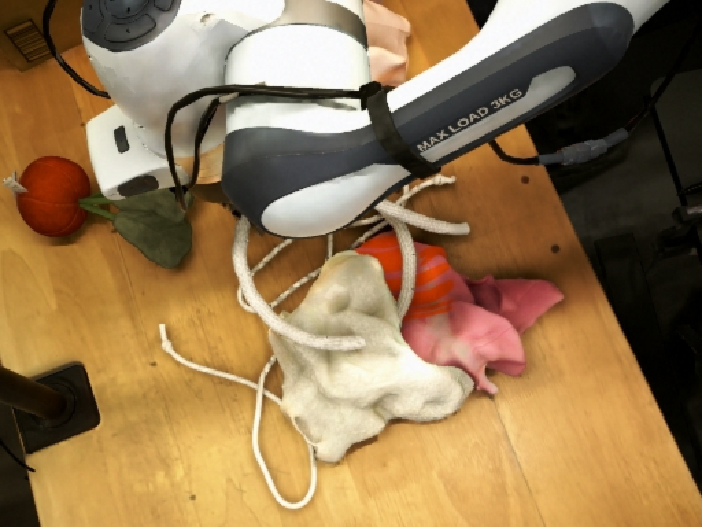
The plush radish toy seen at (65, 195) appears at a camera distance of 0.929 meters.
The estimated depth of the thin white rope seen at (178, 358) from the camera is 0.930 meters.
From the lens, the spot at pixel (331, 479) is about 0.887 meters away.
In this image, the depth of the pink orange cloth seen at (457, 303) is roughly 0.875 meters.
